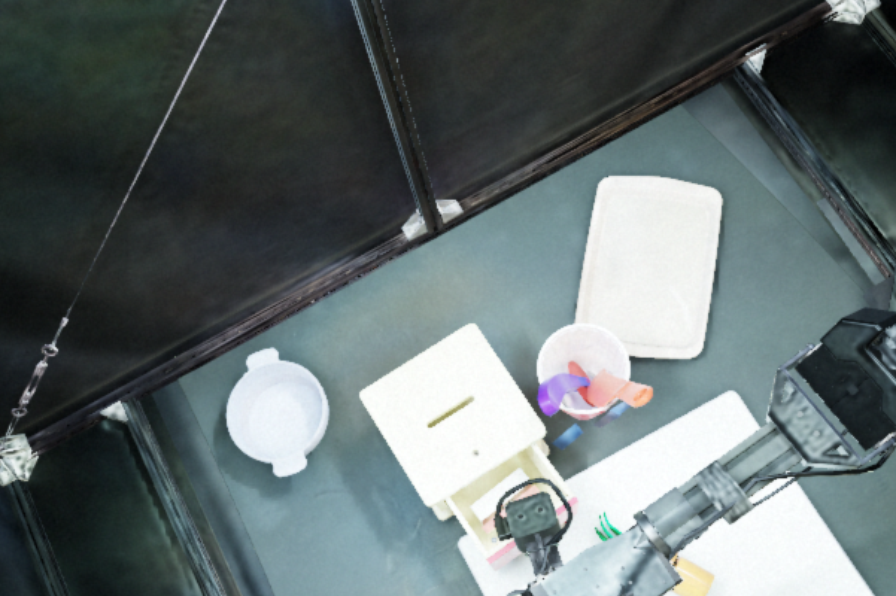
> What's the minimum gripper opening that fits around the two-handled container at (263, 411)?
~0.12 m.
